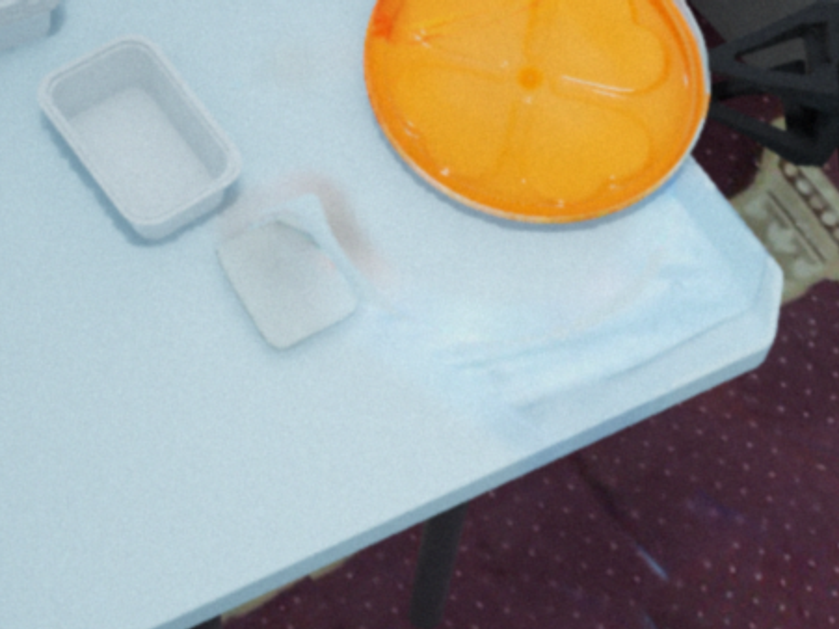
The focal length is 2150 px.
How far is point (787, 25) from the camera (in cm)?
128.3
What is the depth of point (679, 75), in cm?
130.1
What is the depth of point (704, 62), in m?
1.30
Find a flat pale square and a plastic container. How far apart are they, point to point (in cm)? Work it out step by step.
Flat pale square: at (304, 293), depth ≈ 120.8 cm
Plastic container: at (172, 164), depth ≈ 123.0 cm
Gap in the image plane ≈ 11.0 cm
Depth gap = 123.0 - 120.8 = 2.2 cm
Distance = √(gap in the image plane² + depth gap²) = √(11.0² + 2.2²) = 11.2 cm
